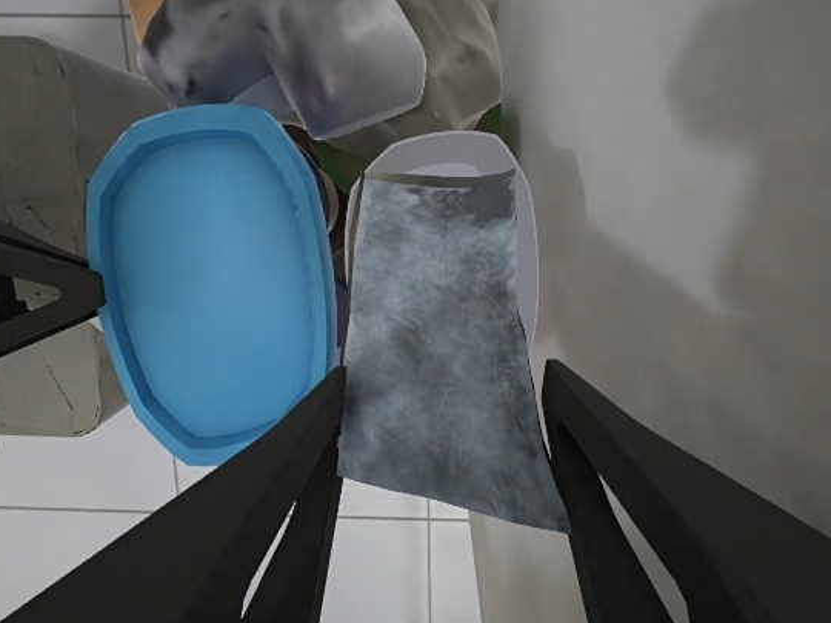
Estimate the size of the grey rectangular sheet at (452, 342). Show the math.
Physical size ≈ 9.7 cm
Endpoints: (451, 177), (454, 505)
Size in the image = √((454 - 451)² + (505 - 177)²) = 328 px
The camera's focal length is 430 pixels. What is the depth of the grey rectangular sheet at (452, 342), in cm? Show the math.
Distance from the camera = focal length · physical size / size in the image = 430 · 9.7 / 328 = 12.7 cm
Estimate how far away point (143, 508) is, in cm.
87.6
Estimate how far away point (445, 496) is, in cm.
9.8
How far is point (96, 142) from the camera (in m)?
0.54
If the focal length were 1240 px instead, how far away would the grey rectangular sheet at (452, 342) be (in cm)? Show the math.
Distance from the camera = focal length · physical size / size in the image = 1240 · 9.7 / 328 = 36.7 cm
